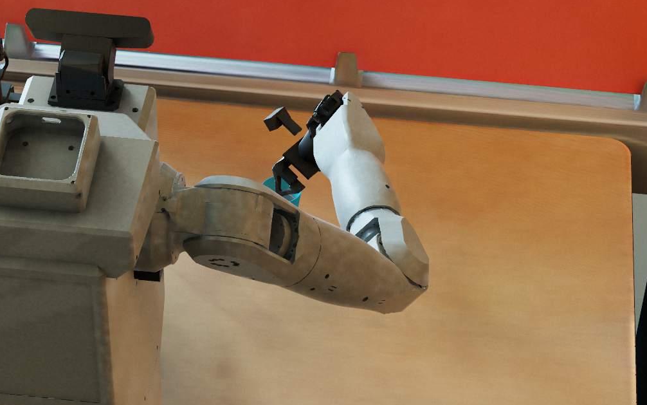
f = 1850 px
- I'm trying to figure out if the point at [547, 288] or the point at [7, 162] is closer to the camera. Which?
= point at [7, 162]
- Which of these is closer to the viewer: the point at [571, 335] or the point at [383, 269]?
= point at [383, 269]
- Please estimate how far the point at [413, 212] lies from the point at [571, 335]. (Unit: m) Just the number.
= 0.42
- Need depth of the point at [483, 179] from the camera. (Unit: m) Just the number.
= 3.64
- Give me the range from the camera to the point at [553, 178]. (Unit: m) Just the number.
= 3.65
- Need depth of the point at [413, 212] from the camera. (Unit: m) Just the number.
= 3.57
